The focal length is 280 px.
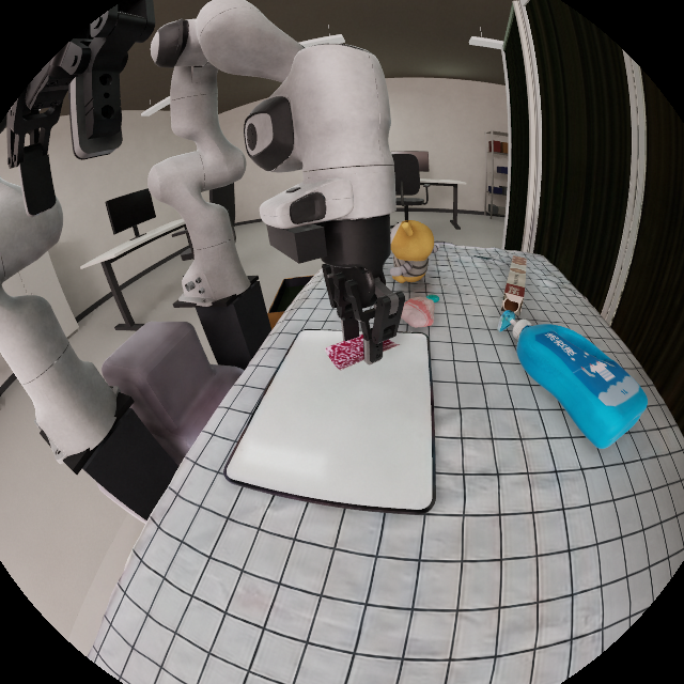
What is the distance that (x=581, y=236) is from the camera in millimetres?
581

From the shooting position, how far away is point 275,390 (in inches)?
14.77

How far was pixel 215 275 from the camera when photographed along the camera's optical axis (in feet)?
2.070

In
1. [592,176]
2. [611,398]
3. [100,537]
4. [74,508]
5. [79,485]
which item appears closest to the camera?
[611,398]

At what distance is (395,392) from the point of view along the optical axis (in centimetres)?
35.1

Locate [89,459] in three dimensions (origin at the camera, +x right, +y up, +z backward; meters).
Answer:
(-0.389, -0.180, -0.278)

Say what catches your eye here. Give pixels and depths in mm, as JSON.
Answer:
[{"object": "blue detergent bottle", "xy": [581, 385], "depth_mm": 247}, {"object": "whiteboard", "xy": [301, 413], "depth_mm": 338}, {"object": "yellow plush toy", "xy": [409, 263], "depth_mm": 577}, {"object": "long baking paper box", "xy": [514, 277], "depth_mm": 538}]

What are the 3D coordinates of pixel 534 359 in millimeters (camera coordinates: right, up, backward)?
(261, -24, -316)

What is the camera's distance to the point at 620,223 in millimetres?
396

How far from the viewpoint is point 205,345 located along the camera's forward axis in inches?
67.62

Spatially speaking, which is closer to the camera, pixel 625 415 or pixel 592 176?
pixel 625 415

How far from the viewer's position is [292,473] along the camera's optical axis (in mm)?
267

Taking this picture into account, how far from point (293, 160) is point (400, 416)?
0.307m

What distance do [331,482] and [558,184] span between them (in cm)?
108.9

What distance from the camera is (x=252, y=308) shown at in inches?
29.16

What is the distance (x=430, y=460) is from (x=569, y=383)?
203 mm

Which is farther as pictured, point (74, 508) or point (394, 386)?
point (74, 508)

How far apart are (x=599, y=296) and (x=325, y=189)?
79.4 cm
